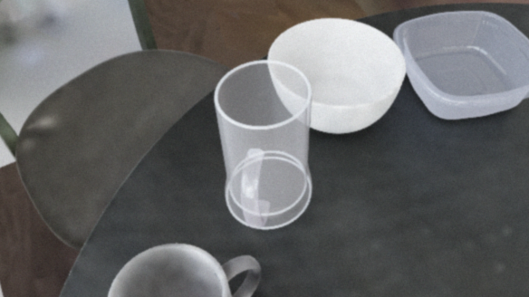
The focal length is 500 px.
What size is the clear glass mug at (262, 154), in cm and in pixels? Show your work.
True size: about 15.9 cm
Edge pixels: (262, 60), (263, 229)
Size in pixels = sqrt((263 - 262)^2 + (229 - 60)^2) = 169 px
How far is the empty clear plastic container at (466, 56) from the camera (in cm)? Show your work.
True size: about 16.2 cm
Edge pixels: (411, 83), (527, 37)
Size in pixels = sqrt((527 - 411)^2 + (83 - 37)^2) = 125 px
Distance = focal length * true size / size in pixels = 500 * 16.2 / 125 = 64.8 cm
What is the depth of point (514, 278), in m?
0.49
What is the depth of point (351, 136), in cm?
61.2
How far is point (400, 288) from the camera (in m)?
0.48
